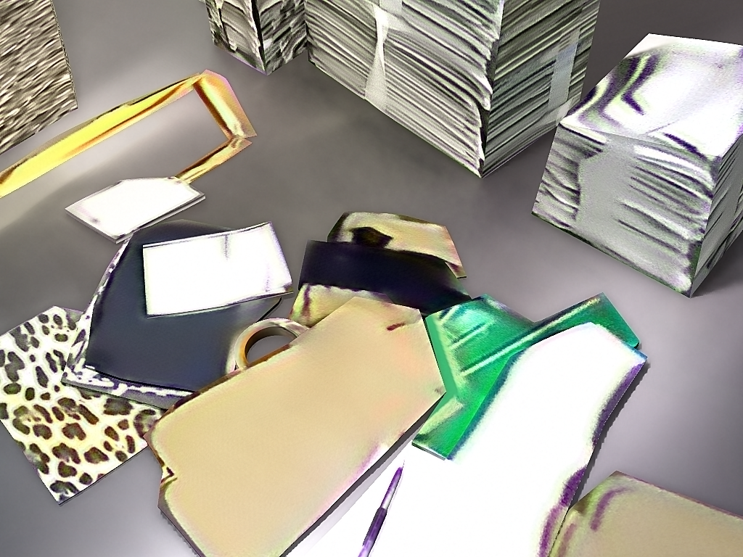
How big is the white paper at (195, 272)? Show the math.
Real size ≈ 13.8 cm
Opposite edges: (145, 282), (284, 257)
Size in pixels = √((284 - 145)² + (282 - 257)²) = 141 px
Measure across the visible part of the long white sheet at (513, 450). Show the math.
Real size ≈ 10.6 cm
Opposite edges: (467, 426), (578, 484)
Size in pixels = √((578 - 467)² + (484 - 426)²) = 125 px
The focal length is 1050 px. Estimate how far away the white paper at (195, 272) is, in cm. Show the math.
Depth = focal length × real size / size in pixels = 1050 × 13.8 / 141 = 102.8 cm
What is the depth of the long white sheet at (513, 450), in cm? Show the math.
Depth = focal length × real size / size in pixels = 1050 × 10.6 / 125 = 89.0 cm
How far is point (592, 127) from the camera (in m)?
0.965
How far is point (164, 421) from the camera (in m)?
0.908
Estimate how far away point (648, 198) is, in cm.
96.9
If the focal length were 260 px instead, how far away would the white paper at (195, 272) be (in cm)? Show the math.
Depth = focal length × real size / size in pixels = 260 × 13.8 / 141 = 25.4 cm
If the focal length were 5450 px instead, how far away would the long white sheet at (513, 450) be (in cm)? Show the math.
Depth = focal length × real size / size in pixels = 5450 × 10.6 / 125 = 462.2 cm
